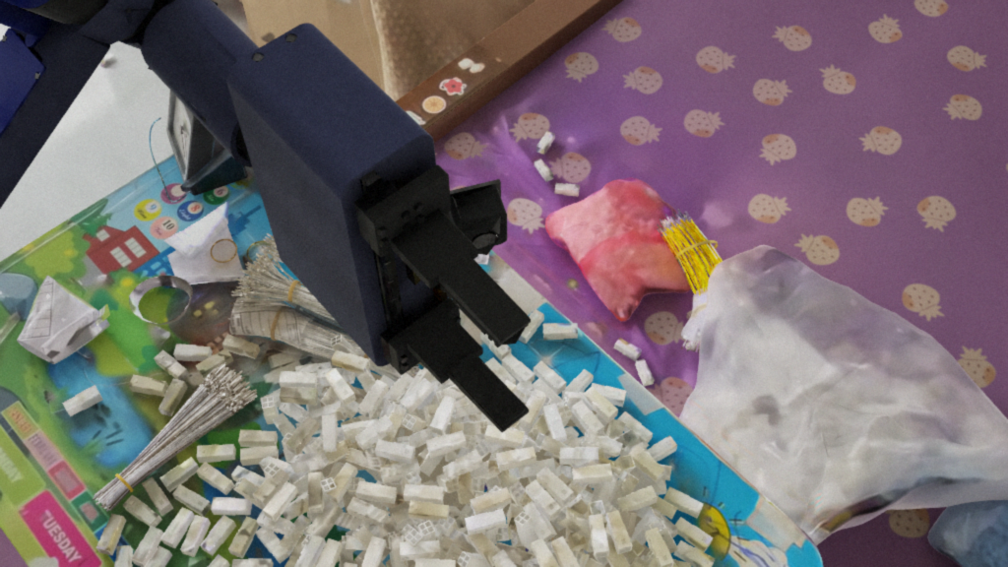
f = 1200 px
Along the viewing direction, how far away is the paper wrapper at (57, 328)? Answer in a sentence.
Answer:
Along the camera's viewing axis, the paper wrapper at (57, 328) is 90.7 centimetres out.
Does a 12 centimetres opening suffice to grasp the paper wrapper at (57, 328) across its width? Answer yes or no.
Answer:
Yes.
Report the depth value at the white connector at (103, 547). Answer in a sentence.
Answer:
Seen from the camera, the white connector at (103, 547) lies at a depth of 82.1 centimetres.
